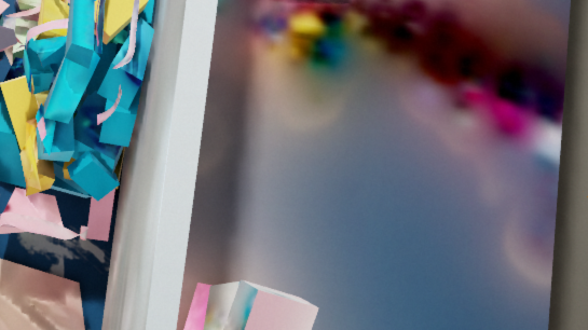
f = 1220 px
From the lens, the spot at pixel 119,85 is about 139 cm away.
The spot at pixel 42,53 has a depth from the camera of 140 cm.
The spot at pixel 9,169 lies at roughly 154 cm from the camera.
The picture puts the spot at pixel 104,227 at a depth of 154 cm.
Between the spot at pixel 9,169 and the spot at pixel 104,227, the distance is 14 cm.
